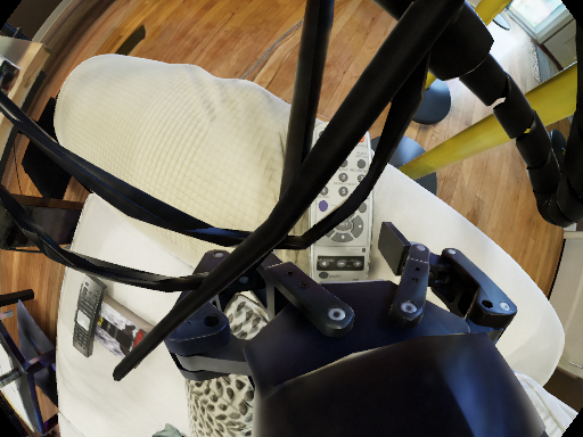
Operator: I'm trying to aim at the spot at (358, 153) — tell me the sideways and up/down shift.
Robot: Right 0.022 m, up 0.053 m
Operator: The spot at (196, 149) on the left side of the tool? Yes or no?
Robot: Yes
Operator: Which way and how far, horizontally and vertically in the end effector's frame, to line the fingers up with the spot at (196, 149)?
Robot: Left 0.108 m, up 0.055 m
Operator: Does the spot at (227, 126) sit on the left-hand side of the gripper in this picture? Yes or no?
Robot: Yes
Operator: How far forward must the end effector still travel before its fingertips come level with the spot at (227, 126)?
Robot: About 0.050 m
